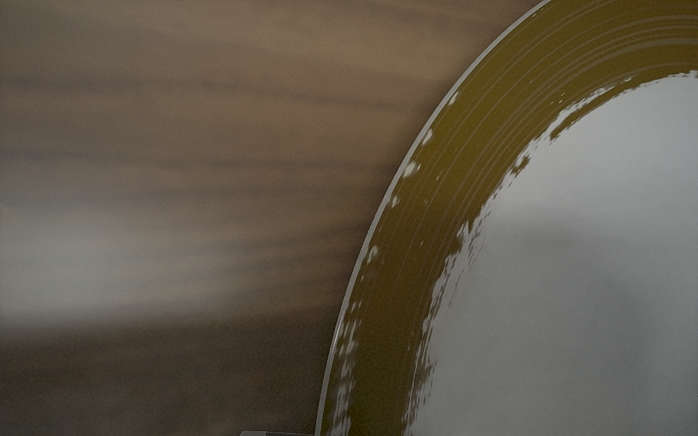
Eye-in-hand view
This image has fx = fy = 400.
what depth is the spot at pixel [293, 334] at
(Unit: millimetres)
98
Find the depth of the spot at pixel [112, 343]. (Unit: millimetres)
86
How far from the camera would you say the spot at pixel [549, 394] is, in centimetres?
10.8
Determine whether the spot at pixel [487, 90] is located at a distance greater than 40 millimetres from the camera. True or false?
true
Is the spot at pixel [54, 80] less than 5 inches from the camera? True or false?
true
